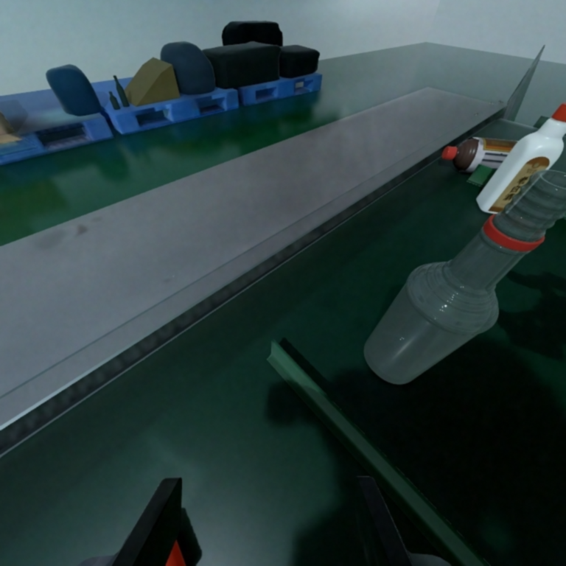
> Camera view: the clear bottle located at (432,332) left or right of the gripper?
A. left
B. right
B. right
> How far ahead along the tool axis is the clear bottle located at (432,332) from the TCP?
A. 3.3 inches
B. 7.1 inches
A. 3.3 inches
> I'm trying to aim at the point at (11,367) — tell me the sideways and up/down shift.
A. left 11.5 inches / up 0.0 inches
B. right 11.5 inches / up 0.0 inches
A. left 11.5 inches / up 0.0 inches
> depth from camera for the point at (21,322)
A. 17.1 inches
B. 12.0 inches
C. 35.0 inches
D. 24.5 inches
B. 12.0 inches
> left or right of the gripper, the point at (68,287)?
A. right
B. left
B. left
> Aligning with the point at (21,322). Lateral correction? Vertical correction?
A. left 12.6 inches / up 1.8 inches
B. right 12.6 inches / up 1.8 inches
C. right 12.6 inches / down 1.8 inches
D. left 12.6 inches / down 1.8 inches
A. left 12.6 inches / up 1.8 inches
